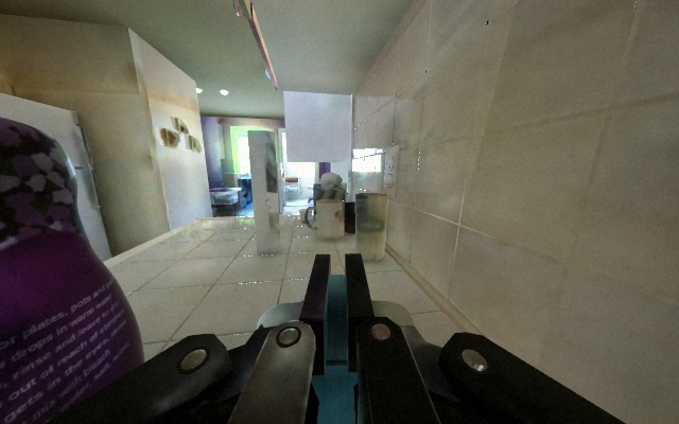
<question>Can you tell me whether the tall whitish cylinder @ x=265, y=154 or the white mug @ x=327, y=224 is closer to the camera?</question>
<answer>tall whitish cylinder</answer>
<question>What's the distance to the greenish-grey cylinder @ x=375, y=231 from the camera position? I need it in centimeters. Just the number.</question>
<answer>41.5</answer>
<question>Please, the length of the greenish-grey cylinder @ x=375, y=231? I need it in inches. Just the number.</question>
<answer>5.9</answer>
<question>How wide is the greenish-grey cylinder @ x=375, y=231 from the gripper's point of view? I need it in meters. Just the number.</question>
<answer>0.063</answer>
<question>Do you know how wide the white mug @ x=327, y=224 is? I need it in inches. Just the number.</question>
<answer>4.3</answer>
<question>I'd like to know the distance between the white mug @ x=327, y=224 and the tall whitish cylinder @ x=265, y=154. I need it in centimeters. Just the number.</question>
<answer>23.1</answer>
